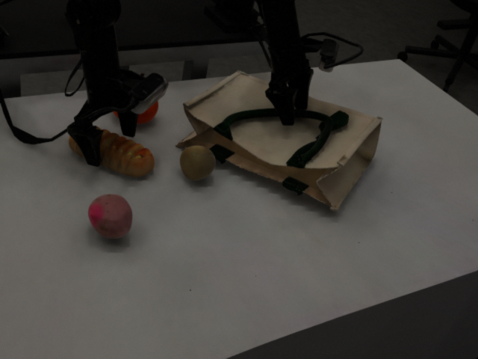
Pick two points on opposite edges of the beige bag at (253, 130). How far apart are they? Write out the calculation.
Actual size ≈ 36.1 cm
Edge pixels: (183, 107), (367, 167)
Apparent size = sqrt((367 - 183)^2 + (167 - 107)^2) = 194 px
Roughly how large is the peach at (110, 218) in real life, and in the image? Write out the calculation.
Actual size ≈ 6.2 cm
Edge pixels: (110, 193), (110, 238)
Apparent size = 238 - 193 = 45 px
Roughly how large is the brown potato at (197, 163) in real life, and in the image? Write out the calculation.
Actual size ≈ 6.0 cm
Edge pixels: (180, 163), (215, 163)
Apparent size = 215 - 180 = 35 px
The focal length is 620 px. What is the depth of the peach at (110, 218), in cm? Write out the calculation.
Depth = focal length * actual size / apparent size = 620 * 6.2 / 45 = 85.4 cm
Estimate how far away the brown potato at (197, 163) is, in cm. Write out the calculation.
Depth = focal length * actual size / apparent size = 620 * 6.0 / 35 = 106.3 cm
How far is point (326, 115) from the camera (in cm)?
112.6
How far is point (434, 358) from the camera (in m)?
1.126
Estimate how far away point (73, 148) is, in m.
1.022
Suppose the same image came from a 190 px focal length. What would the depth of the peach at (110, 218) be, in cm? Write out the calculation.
Depth = focal length * actual size / apparent size = 190 * 6.2 / 45 = 26.2 cm
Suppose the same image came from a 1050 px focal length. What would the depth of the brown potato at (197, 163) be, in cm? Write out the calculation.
Depth = focal length * actual size / apparent size = 1050 * 6.0 / 35 = 180.0 cm
